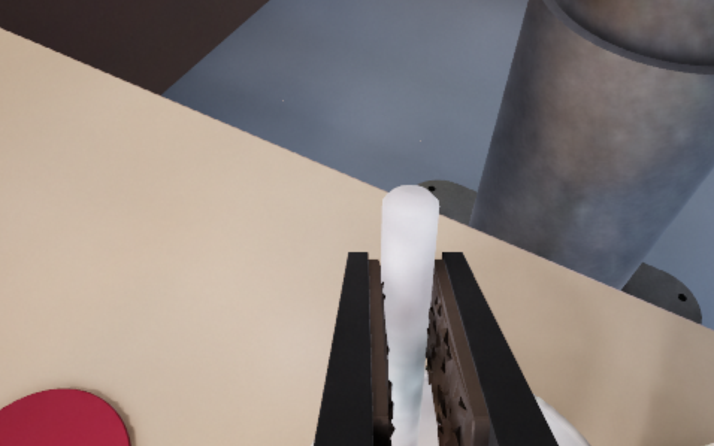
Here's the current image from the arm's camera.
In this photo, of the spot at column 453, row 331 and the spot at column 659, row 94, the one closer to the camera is the spot at column 453, row 331.
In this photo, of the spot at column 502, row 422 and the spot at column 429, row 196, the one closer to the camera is the spot at column 502, row 422.
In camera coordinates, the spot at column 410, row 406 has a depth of 5 inches.
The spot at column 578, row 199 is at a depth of 15 inches.
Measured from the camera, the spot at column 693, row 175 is 14 inches away.
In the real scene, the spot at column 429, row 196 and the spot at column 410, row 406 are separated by 2 inches, point to point.
